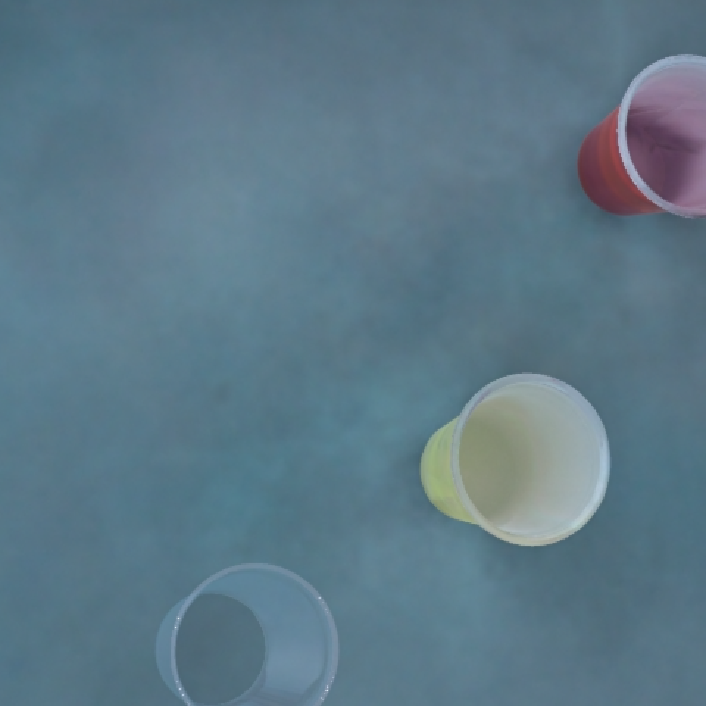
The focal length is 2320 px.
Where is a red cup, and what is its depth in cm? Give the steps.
Position in the image: (680, 156)
Endpoints: (670, 212), (674, 55)
Size in the image = √((674 - 670)² + (212 - 55)²) = 157 px
Physical size ≈ 7.2 cm
Depth = focal length · physical size / size in the image = 2320 · 7.2 / 157 = 106.4 cm
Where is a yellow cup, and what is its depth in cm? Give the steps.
Position in the image: (550, 475)
Endpoints: (465, 521), (588, 403)
Size in the image = √((588 - 465)² + (521 - 403)²) = 170 px
Physical size ≈ 7.8 cm
Depth = focal length · physical size / size in the image = 2320 · 7.8 / 170 = 106.4 cm
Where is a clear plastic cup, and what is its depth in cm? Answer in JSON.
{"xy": [225, 627], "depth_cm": 103.0}
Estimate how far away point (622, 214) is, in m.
1.107
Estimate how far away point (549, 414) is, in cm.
103.6
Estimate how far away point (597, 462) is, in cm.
101.8
